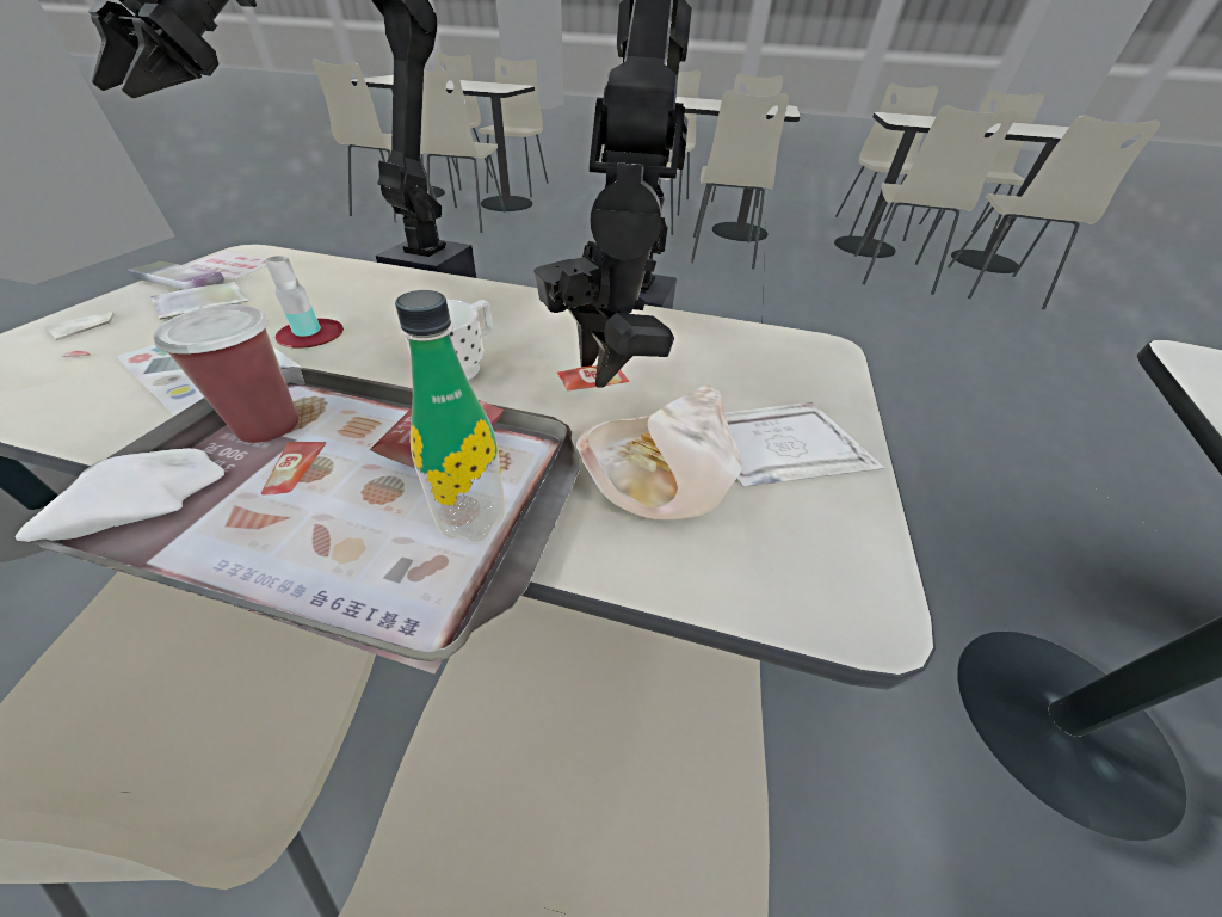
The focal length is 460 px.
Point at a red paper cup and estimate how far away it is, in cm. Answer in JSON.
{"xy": [245, 404], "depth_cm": 46.0}
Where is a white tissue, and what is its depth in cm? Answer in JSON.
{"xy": [173, 479], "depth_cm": 42.3}
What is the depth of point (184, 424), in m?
0.487
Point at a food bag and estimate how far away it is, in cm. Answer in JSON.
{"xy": [695, 484], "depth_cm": 41.8}
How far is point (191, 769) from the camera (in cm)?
55.1
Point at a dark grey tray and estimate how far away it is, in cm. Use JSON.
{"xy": [516, 555], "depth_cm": 38.5}
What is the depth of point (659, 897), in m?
0.485
